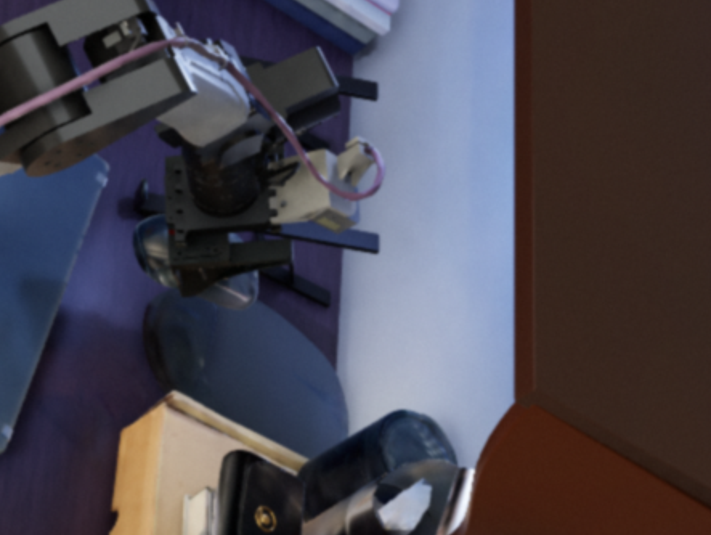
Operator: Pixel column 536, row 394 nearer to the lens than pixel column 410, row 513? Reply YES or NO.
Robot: YES.
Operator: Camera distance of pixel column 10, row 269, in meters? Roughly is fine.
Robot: Roughly 2.0 metres from the viewpoint.
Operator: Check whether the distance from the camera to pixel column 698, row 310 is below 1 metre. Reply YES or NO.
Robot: NO.
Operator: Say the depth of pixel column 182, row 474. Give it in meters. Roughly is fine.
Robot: It's about 2.0 metres away.
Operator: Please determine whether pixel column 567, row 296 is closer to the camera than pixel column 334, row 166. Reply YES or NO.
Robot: YES.
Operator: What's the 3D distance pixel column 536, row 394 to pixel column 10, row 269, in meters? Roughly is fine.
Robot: That's roughly 0.6 metres.
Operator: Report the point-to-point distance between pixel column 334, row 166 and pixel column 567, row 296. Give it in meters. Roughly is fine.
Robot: Somewhere around 0.4 metres.
